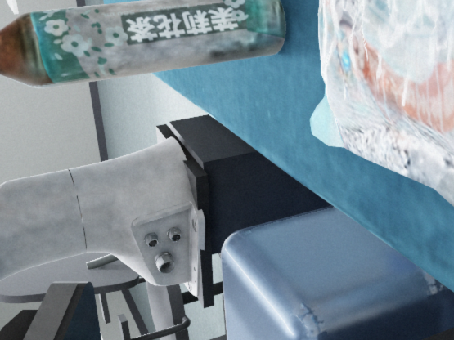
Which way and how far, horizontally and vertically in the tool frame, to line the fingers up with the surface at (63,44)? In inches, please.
5.6 inches left and 1.1 inches down.
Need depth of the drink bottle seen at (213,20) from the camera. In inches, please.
17.7 inches.
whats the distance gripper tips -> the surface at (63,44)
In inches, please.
12.9 inches.
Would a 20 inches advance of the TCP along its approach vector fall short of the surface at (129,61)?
No.
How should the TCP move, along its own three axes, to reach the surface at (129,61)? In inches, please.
4.0 inches left, 1.8 inches down and 12.4 inches forward.
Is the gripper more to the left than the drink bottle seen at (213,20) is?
No.
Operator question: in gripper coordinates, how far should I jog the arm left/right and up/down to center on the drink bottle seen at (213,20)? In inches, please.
1.8 inches left and 1.0 inches down.
